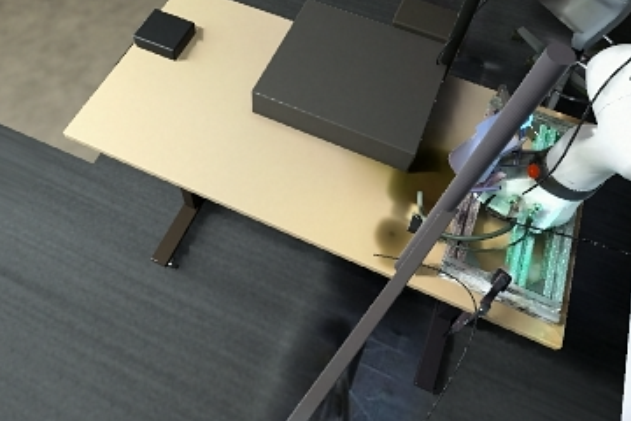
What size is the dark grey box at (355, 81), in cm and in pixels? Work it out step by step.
Physical size ~ 41.0 cm
Edges: (276, 50), (430, 110)
Apparent size = sqrt((430 - 276)**2 + (110 - 50)**2) = 165 px
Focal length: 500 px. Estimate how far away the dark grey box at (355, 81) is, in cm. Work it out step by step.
Distance from the camera = focal length * physical size / apparent size = 500 * 41.0 / 165 = 124.2 cm
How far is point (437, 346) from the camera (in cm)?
184.1
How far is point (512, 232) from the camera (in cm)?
113.5
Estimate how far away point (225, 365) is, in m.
1.87
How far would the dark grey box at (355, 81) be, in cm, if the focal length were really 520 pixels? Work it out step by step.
Distance from the camera = focal length * physical size / apparent size = 520 * 41.0 / 165 = 129.2 cm
